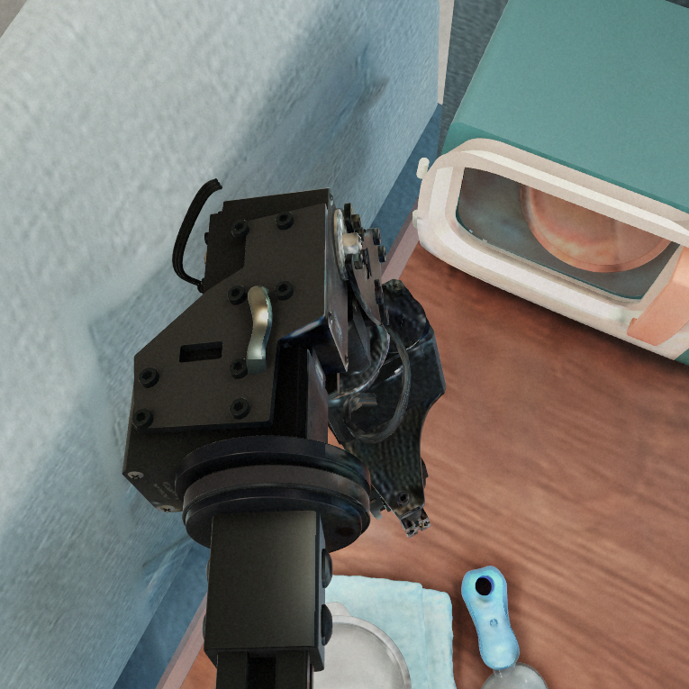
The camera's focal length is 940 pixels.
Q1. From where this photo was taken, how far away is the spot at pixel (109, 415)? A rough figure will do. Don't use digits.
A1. Twenty inches.

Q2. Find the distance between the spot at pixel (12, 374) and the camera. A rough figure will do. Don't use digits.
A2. Eighteen inches.

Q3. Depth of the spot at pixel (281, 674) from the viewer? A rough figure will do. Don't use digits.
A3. Eight inches.

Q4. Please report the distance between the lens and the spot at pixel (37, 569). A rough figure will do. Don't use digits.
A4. Twenty inches.

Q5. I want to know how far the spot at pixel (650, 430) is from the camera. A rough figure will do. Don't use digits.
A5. Twenty inches.

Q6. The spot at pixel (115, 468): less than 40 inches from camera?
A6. Yes.

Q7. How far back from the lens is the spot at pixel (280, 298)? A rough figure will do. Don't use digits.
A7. Ten inches.

